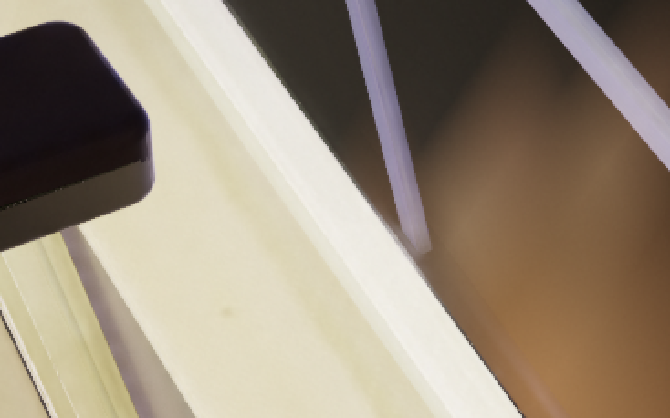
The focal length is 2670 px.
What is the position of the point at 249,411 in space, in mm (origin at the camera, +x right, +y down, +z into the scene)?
(-32, 75, 994)

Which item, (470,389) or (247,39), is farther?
(247,39)

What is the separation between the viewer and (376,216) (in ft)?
3.127

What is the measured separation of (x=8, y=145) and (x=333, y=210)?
68.6 cm

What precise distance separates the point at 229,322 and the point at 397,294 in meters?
0.110

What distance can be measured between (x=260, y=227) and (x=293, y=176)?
0.080m

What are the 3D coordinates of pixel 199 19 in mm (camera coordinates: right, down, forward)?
(-52, -73, 1025)

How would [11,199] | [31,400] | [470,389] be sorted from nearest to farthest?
[11,199] < [470,389] < [31,400]

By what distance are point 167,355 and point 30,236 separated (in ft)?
2.441

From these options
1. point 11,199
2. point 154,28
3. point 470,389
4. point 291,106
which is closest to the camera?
point 11,199

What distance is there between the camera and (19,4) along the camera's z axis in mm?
1142

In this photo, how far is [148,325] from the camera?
102.6cm

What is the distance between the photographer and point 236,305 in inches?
40.34

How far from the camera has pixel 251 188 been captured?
1.059m

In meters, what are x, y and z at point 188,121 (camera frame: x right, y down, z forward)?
(-0.059, -0.035, 1.086)

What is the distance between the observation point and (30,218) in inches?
10.76

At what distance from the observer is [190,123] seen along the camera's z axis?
3.559ft

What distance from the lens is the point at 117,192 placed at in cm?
27.7

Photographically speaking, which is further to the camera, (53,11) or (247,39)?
(53,11)

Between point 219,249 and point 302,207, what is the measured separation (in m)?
0.043

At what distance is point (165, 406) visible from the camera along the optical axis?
5.130ft

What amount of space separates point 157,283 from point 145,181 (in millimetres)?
761

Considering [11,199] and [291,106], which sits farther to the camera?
[291,106]
